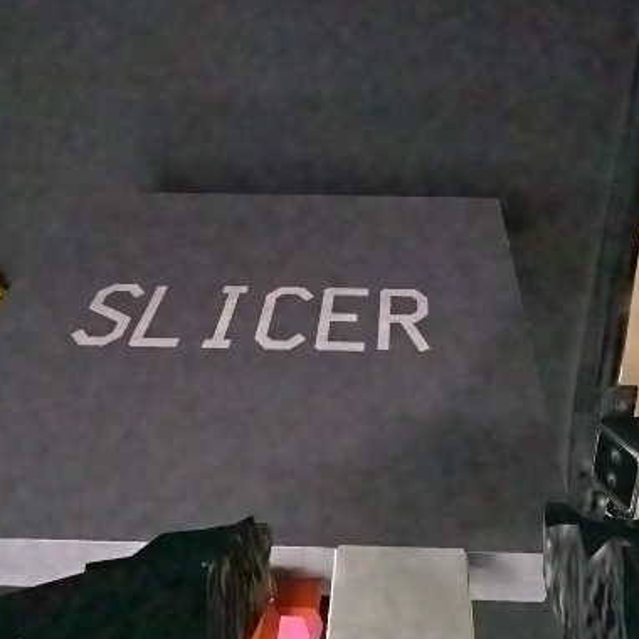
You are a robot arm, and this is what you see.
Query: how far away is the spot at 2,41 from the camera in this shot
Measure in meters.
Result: Depth: 0.307 meters.
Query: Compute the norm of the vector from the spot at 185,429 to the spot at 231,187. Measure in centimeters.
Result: My estimate is 18.2 centimeters.
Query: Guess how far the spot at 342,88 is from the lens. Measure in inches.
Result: 11.1 inches from the camera.
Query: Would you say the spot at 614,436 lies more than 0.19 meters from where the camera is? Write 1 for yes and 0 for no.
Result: 1
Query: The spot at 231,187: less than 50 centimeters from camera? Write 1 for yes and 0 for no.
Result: 1
